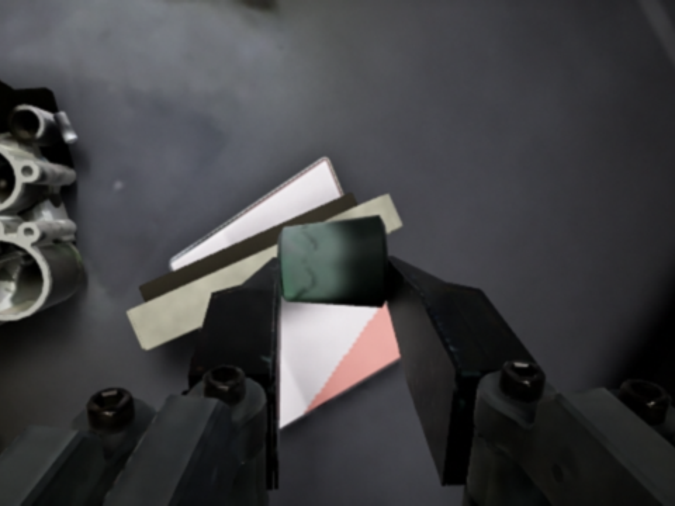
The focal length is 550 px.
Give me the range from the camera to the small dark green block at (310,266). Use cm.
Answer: 12.5cm
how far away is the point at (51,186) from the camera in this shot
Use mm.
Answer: 231mm
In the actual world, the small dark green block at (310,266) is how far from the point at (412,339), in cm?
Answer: 3.2cm
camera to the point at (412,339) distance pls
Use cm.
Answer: 10.3cm
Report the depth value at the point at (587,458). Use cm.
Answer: 5.5cm
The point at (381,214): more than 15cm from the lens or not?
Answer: yes
